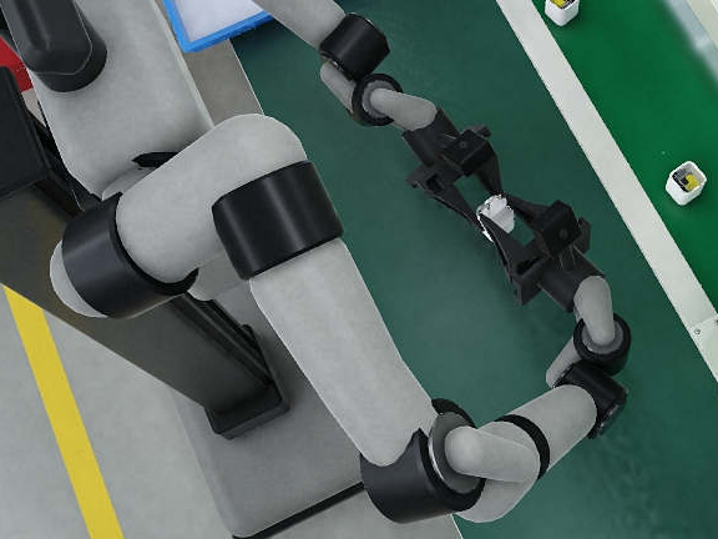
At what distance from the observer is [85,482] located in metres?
2.032

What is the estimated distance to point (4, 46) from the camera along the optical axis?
1811 millimetres

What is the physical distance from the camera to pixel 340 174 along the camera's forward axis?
4.383ft

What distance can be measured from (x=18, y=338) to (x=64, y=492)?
0.340m

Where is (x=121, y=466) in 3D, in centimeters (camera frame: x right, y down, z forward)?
(-46.9, 38.8, 203.2)

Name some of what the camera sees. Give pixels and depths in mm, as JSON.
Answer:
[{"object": "blue tray", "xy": [229, 30], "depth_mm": 1379}]

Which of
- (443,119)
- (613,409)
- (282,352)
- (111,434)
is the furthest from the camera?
(111,434)

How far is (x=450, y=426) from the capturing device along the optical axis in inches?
30.86

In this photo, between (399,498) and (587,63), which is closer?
(399,498)

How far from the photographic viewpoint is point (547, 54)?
1.346 m

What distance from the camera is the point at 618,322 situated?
40.26 inches

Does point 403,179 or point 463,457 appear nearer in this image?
point 463,457

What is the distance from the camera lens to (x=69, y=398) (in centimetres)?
208.9

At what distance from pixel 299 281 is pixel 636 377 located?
0.616 metres

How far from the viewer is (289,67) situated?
4.571ft

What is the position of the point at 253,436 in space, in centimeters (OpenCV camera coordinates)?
(-18.6, 29.4, 180.5)

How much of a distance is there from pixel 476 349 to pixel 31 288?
521mm

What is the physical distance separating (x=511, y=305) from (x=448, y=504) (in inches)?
20.66
